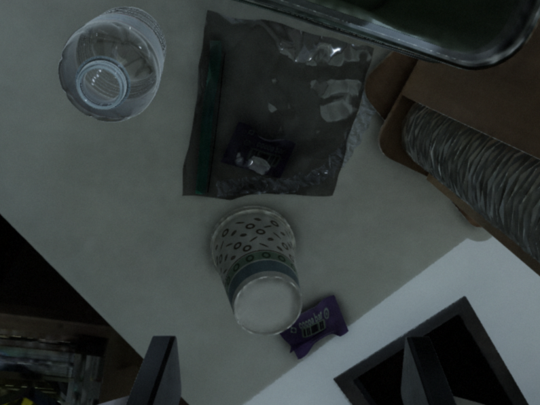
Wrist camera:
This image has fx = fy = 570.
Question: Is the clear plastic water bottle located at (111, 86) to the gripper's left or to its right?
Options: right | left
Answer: left

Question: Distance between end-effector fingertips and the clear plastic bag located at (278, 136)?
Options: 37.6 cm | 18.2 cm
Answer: 37.6 cm

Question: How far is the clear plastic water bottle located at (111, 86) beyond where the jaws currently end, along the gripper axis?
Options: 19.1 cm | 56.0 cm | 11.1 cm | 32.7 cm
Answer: 32.7 cm

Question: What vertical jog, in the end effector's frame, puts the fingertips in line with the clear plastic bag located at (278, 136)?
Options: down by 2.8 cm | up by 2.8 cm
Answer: down by 2.8 cm

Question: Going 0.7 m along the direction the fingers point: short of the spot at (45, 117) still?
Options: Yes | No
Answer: No

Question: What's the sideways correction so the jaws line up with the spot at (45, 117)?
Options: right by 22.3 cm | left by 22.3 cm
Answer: left by 22.3 cm

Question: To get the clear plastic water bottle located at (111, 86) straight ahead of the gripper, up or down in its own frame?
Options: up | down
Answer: up

